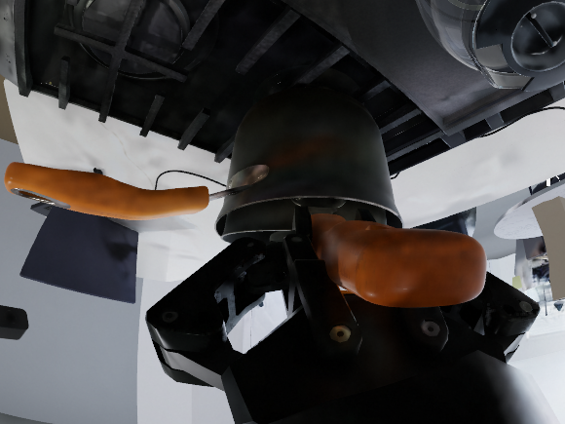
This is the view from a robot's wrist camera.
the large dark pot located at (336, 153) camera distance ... 0.24 m
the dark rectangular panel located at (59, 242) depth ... 0.53 m
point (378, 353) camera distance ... 0.07 m
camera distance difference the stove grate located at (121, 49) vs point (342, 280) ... 0.16 m
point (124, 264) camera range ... 0.70 m
